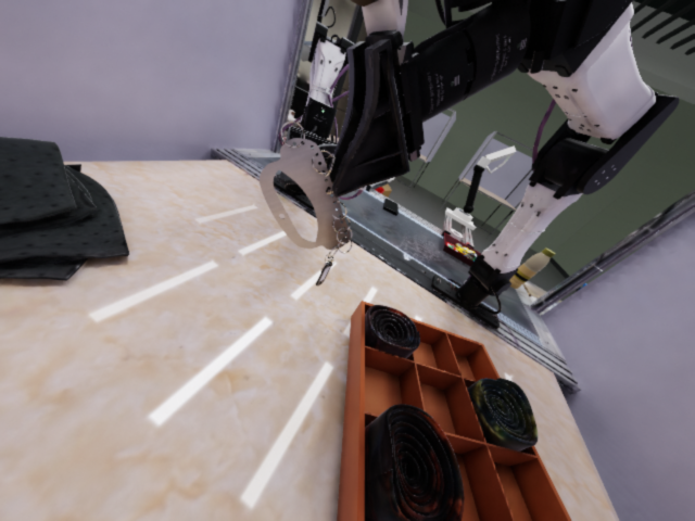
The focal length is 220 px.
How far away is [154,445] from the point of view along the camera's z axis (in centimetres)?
19.8

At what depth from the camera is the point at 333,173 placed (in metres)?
0.251

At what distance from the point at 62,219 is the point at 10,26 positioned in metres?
0.347

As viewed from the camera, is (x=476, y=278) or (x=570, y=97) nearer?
(x=570, y=97)

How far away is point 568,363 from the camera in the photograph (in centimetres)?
59.7

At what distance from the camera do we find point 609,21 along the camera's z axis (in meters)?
0.175

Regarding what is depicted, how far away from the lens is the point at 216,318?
0.307m

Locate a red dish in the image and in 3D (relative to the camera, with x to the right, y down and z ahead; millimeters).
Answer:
[452,251], at (412, -36, 852)

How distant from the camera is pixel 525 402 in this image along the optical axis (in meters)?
0.323

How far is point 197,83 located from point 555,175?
866 millimetres

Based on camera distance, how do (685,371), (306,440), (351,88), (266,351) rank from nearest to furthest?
1. (351,88)
2. (306,440)
3. (266,351)
4. (685,371)

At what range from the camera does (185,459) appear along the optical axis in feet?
0.652

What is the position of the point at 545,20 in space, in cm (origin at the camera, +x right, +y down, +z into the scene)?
(16.0, -19.4, 17.5)

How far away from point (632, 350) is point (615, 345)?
3.5 centimetres

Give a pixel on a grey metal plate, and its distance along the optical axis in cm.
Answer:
(331,229), 29.4 cm

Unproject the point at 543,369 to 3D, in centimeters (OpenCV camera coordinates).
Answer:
(48.1, 26.8, 53.2)

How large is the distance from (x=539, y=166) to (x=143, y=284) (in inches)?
25.61

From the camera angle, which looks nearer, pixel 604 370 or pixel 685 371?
pixel 685 371

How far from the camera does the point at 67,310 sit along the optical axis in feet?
0.809
